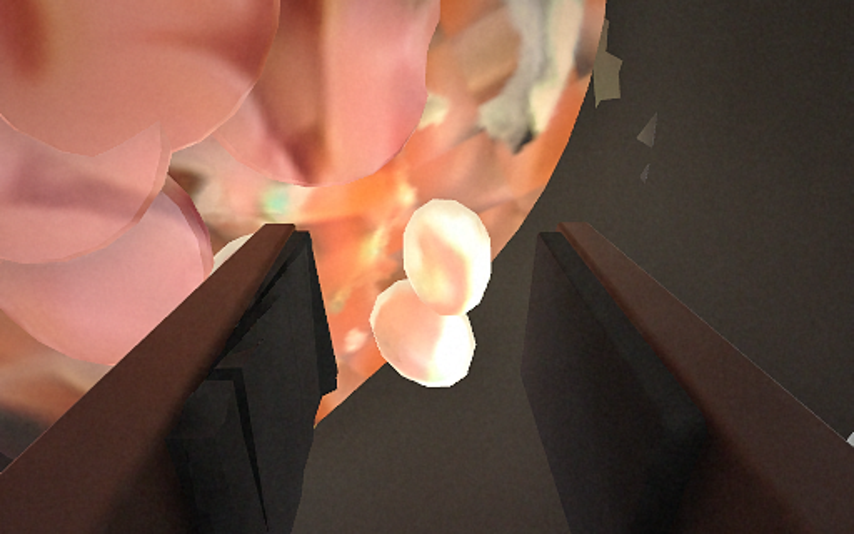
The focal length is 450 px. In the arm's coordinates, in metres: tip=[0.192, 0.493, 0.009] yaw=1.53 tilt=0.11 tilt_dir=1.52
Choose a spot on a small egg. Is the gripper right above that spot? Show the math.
Small egg: at (436, 232)
Going straight down, the gripper lands at: (406, 227)
Gap right in the picture ≈ 0.006 m
Gap up in the picture ≈ 0.001 m
Picture right, in the arm's axes = (cos(yaw), sin(yaw)) = (cos(1.53), sin(1.53)) = (0.041, 0.999)
Picture up, in the arm's axes = (-sin(yaw), cos(yaw)) = (-0.999, 0.041)
Move = gap right * picture right + gap up * picture up = 0.006 * (0.041, 0.999) + 0.001 * (-0.999, 0.041) = (-0.001, 0.006) m
New position = tip + move = (0.192, 0.493) + (-0.001, 0.006) = (0.191, 0.499) m
Length of the move = sqrt((-0.001)^2 + 0.006^2) = 0.006 m
Lined up (within 0.02 m)? 0.006 < 0.02, so yes
